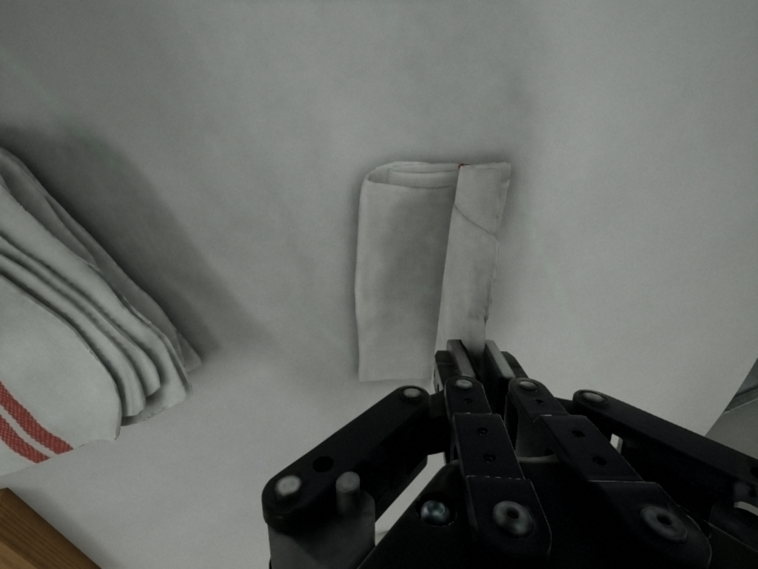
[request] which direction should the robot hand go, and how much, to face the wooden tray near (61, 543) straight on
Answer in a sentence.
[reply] Shift it 28.4cm left and 18.5cm down.
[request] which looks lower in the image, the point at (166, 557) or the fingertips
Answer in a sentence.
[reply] In the image, the point at (166, 557) appears lower than the fingertips.
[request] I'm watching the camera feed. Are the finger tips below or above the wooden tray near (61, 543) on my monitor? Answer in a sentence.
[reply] In the photo, the finger tips are above the wooden tray near (61, 543).
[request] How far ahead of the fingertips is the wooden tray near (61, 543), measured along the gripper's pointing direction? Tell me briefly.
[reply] Around 5.9cm forward.
